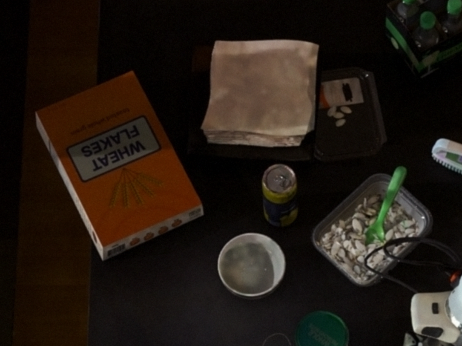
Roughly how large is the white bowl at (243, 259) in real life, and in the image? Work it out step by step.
Real size ~ 11.4 cm
Opposite edges: (218, 265), (285, 265)
Apparent size = 285 - 218 = 67 px
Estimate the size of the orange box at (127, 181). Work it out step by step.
Real size ~ 29.4 cm
Opposite edges: (83, 91), (154, 236)
Apparent size = sqrt((154 - 83)**2 + (236 - 91)**2) = 161 px
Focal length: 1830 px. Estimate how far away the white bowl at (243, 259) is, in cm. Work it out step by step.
Depth = focal length * real size / apparent size = 1830 * 11.4 / 67 = 311.4 cm
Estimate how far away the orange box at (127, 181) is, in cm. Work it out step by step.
Depth = focal length * real size / apparent size = 1830 * 29.4 / 161 = 334.2 cm
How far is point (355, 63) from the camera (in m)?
3.276
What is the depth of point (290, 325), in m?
3.096
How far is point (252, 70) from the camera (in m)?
3.177
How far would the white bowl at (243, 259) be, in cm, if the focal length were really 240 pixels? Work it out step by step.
Depth = focal length * real size / apparent size = 240 * 11.4 / 67 = 40.8 cm
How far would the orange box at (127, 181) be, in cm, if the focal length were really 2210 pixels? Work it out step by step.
Depth = focal length * real size / apparent size = 2210 * 29.4 / 161 = 403.6 cm
